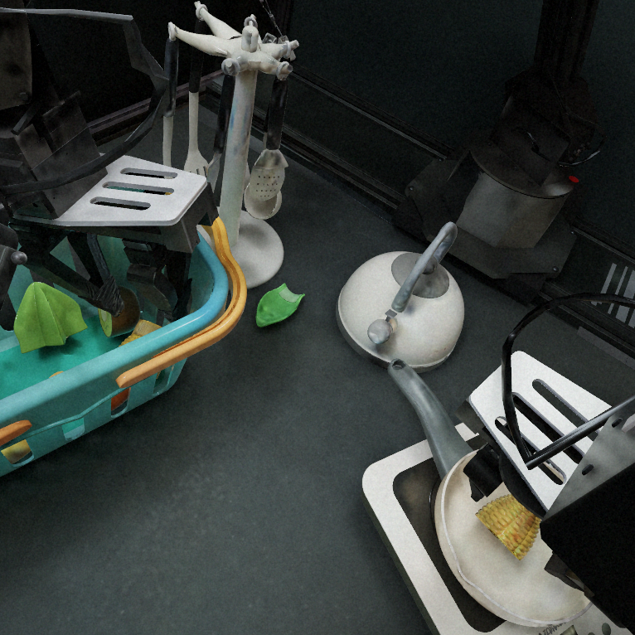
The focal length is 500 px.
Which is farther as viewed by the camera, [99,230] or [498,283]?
[498,283]

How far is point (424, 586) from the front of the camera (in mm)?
334

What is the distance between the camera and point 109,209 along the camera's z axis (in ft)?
0.87

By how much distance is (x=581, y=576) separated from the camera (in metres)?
0.08

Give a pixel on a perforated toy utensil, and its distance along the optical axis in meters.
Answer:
[269, 175], 0.451 meters

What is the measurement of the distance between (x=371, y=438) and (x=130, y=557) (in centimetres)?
20.4

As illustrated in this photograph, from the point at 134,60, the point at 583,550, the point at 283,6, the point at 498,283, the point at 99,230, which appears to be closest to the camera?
the point at 583,550

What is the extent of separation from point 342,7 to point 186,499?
69.3 cm

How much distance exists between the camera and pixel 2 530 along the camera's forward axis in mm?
332

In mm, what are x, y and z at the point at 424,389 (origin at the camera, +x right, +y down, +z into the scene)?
(82, 55, 387)

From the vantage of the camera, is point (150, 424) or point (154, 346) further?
point (150, 424)

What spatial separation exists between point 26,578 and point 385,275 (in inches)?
13.81

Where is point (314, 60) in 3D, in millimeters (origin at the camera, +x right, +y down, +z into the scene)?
(-5, -408, 800)

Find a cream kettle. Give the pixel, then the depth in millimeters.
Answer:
(409, 337), 454 millimeters

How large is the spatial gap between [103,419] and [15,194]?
190mm

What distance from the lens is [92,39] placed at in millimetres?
539

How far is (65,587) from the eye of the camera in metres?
0.32

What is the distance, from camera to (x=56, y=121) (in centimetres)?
24.9

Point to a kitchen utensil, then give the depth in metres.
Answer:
(227,94), 0.376 metres

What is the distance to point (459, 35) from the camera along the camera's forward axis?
0.68 meters
